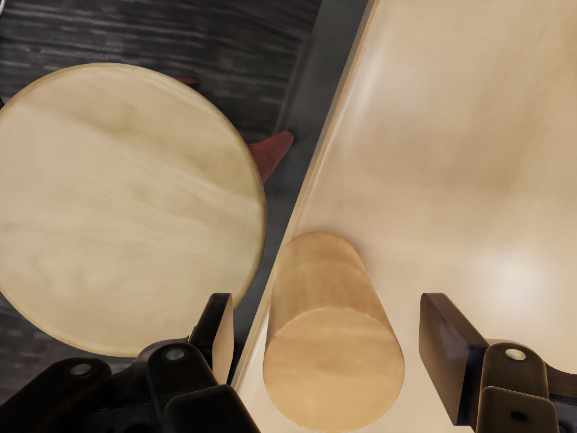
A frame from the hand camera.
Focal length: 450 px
Q1. teleop check: sideways distance from claw to the spot at <160, 283>, in mm? Reply in plain English.
A1. It's 160mm to the left.

Q2. Where does the spot at <189, 296> sit laterally compared with the fingertips, in mm? Reply in plain English.
A2. 127mm to the left, roughly.

Q3. Is the spot at <496, 274> sitting left or right of the fingertips? Reply in plain English.
A3. I'd say right.

Q4. If we only count the gripper's forward direction, how far is the spot at <496, 274> from the fingertips, in mm? Reply in plain English.
A4. 45mm.

